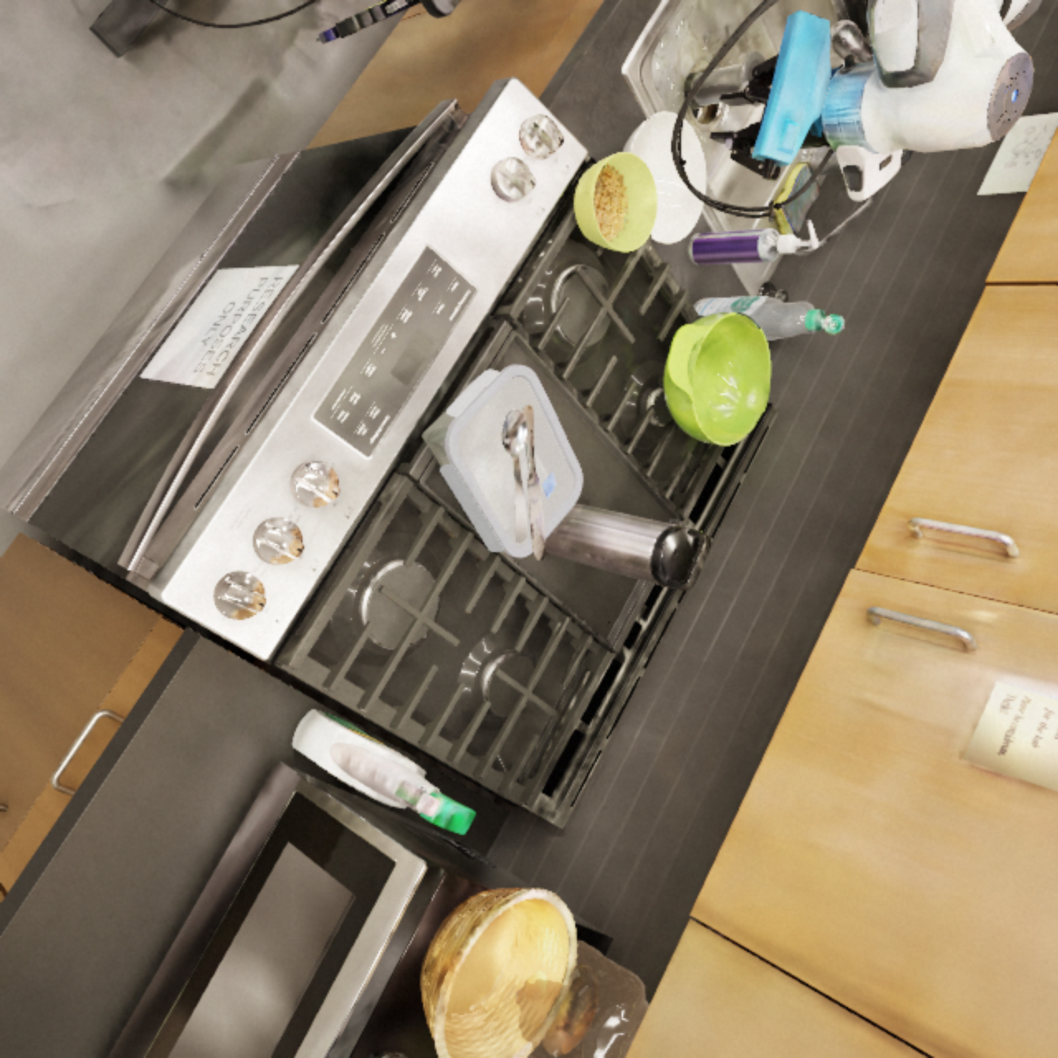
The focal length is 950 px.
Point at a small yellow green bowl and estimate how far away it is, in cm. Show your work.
Pixel: (643, 210)
Opposite edges: (615, 154), (615, 250)
Size in pixels = 250 - 154 = 96 px
Actual size ≈ 11.6 cm
Depth = focal length · actual size / size in pixels = 950 · 11.6 / 96 = 114.8 cm
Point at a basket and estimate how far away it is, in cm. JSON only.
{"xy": [529, 928], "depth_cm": 102.5}
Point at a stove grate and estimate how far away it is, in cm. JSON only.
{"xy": [680, 305], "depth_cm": 136.2}
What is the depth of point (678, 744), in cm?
135.5
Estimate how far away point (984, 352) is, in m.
1.064
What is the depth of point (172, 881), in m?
1.088
